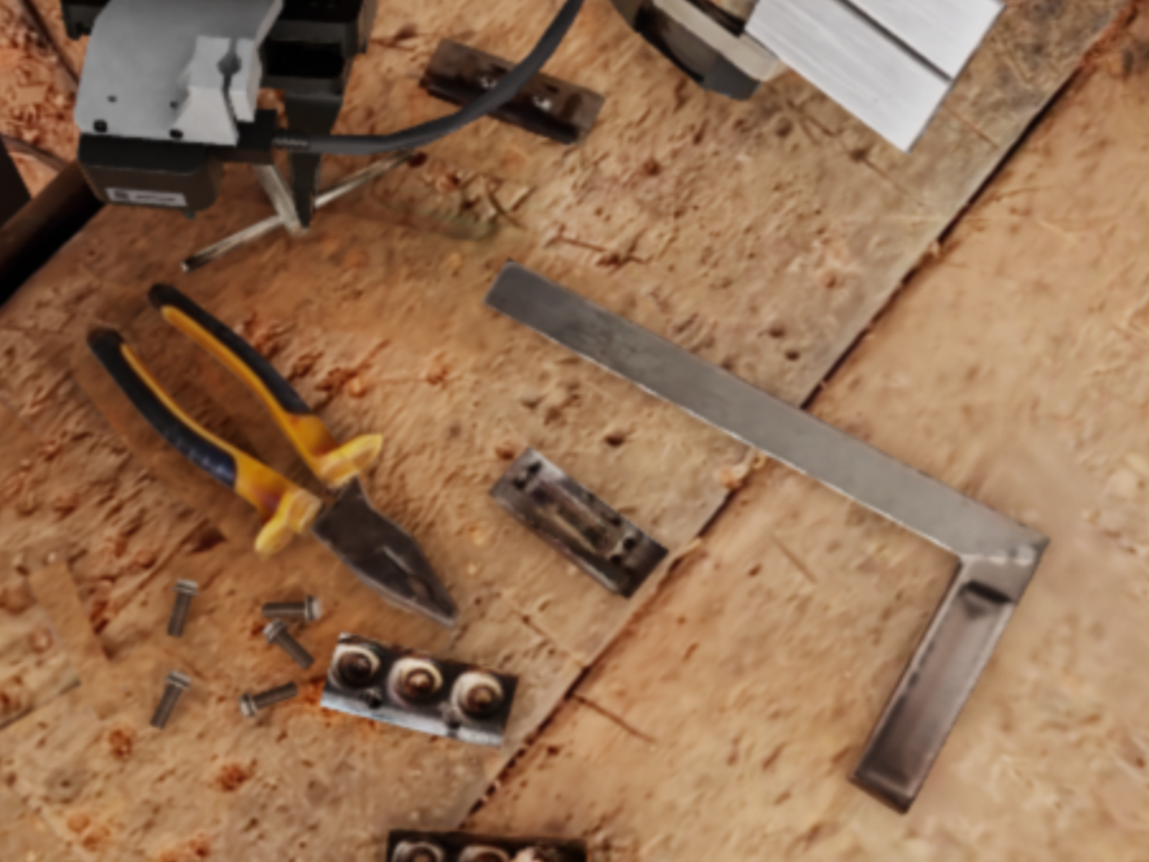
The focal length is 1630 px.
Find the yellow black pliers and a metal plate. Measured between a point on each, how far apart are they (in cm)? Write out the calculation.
Yellow black pliers: at (357, 537), depth ≈ 74.5 cm
Metal plate: at (392, 677), depth ≈ 73.4 cm
Gap in the image plane ≈ 6.6 cm
Depth gap = 74.5 − 73.4 = 1.1 cm
Total distance = √(gap in the image plane² + depth gap²) = √(6.6² + 1.1²) = 6.7 cm
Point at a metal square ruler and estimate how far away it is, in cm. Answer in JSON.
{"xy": [916, 738], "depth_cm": 73.0}
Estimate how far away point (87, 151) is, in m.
0.520
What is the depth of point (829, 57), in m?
0.769
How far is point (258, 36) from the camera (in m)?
0.530
